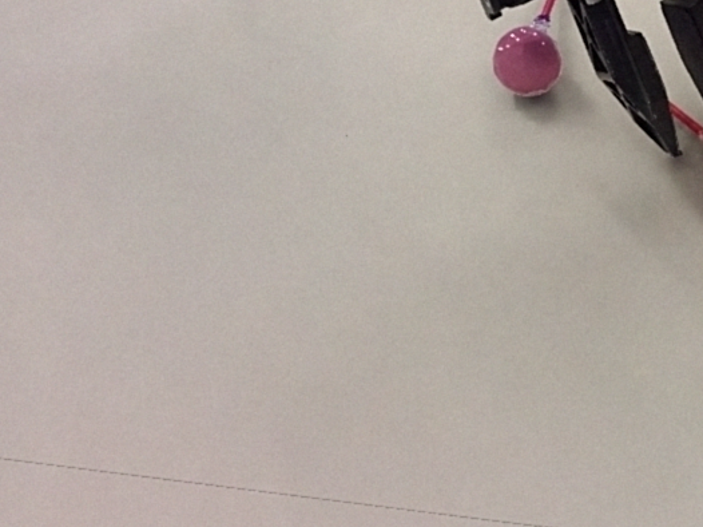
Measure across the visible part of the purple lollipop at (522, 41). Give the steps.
Actual size ≈ 2.3 cm
Edge pixels: (497, 42), (555, 41)
Size in the image = √((555 - 497)² + (42 - 41)²) = 58 px
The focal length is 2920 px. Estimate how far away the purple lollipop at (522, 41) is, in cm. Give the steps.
Depth = focal length × actual size / size in the image = 2920 × 2.3 / 58 = 115.8 cm
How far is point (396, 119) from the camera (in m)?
1.135
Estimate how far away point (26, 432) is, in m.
1.026
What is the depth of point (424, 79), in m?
1.152
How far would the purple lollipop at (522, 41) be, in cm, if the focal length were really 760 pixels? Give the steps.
Depth = focal length × actual size / size in the image = 760 × 2.3 / 58 = 30.1 cm
